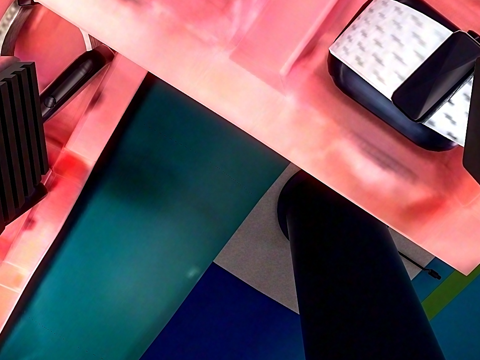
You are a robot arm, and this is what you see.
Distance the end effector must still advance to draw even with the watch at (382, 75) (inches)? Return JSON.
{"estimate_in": 1.0}
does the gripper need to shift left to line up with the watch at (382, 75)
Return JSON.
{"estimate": false}
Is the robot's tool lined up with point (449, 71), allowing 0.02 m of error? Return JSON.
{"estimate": false}
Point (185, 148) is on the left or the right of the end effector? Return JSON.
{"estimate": "left"}
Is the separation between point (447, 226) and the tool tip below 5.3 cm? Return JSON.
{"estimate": false}
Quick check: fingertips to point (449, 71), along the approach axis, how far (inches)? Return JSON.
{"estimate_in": 0.7}
